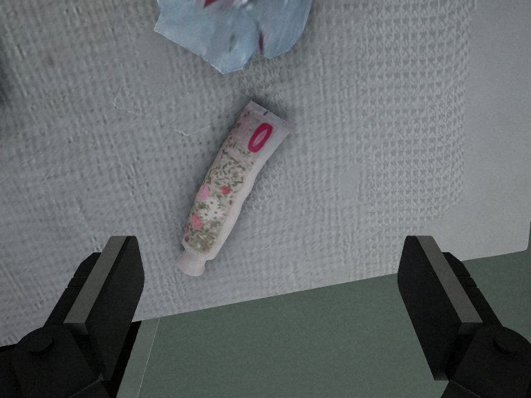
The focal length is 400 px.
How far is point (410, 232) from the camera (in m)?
0.432
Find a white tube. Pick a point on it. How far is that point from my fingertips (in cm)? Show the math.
Where the fingertips would meet: pixel (270, 246), depth ≈ 13.7 cm
White tube: pixel (238, 179), depth ≈ 37.7 cm
Ahead = object depth - fingertip depth = 37.7 - 13.7 = 24.0 cm
Right of the fingertips ≈ -2.7 cm
Down from the fingertips ≈ -3.4 cm
Distance = √(ahead² + right² + down²) = √(24.0² + (-2.7)² + (-3.4)²) = 24.4 cm
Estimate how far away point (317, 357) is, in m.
1.485
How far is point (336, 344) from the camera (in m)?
1.455
